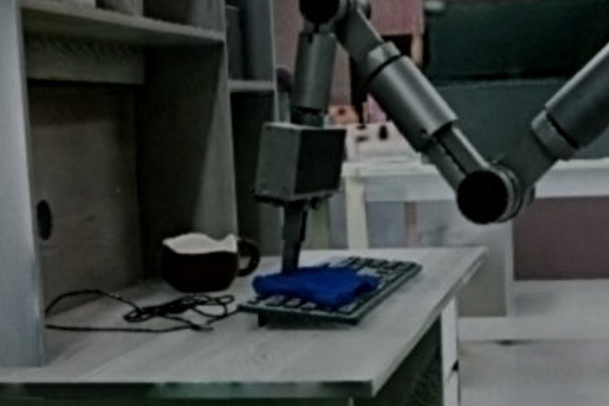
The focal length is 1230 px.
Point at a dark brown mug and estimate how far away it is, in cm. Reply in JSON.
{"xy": [203, 257], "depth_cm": 159.5}
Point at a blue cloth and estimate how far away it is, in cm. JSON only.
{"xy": [311, 289], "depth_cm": 130.5}
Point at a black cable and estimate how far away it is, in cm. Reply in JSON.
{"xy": [176, 304], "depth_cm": 139.0}
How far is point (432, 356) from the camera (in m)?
1.741
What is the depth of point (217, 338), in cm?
127.2
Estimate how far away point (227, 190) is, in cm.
174.9
